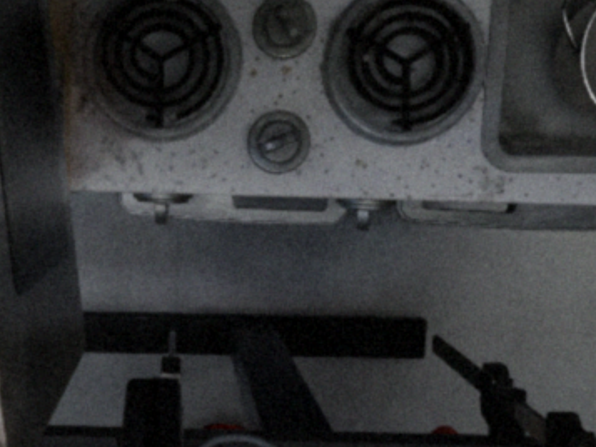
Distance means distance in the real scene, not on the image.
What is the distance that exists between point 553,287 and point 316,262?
40.8 centimetres

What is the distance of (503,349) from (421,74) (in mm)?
784

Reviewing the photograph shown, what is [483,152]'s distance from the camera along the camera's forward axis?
0.625 metres

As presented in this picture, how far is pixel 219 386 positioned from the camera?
46.67 inches

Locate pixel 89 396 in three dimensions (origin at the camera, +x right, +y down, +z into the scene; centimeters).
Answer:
(-36.6, 30.5, 114.7)

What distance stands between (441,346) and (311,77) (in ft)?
0.930

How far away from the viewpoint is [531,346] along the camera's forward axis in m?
1.272

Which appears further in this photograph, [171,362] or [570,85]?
[570,85]

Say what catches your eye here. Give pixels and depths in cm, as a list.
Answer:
- door (15, 381): 19.8 cm

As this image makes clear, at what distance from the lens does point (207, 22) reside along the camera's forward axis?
558mm

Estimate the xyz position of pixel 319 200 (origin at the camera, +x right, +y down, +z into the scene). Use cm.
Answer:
(3.1, -3.7, 118.6)

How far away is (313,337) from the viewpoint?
116.8cm

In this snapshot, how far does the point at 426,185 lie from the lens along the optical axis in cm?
62.1

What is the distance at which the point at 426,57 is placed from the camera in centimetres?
60.5

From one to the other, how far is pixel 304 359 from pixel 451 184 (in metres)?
0.653

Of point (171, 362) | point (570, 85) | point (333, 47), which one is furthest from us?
point (570, 85)

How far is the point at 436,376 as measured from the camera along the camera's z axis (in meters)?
1.249
